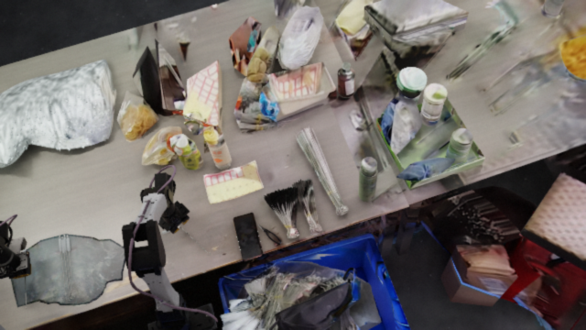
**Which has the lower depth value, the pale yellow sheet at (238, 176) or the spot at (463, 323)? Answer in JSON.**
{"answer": "pale yellow sheet at (238, 176)"}

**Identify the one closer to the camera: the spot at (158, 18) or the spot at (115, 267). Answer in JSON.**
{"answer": "spot at (115, 267)"}

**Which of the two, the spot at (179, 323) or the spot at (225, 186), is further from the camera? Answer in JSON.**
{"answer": "spot at (225, 186)"}

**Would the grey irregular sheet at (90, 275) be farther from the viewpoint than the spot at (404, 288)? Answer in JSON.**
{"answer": false}

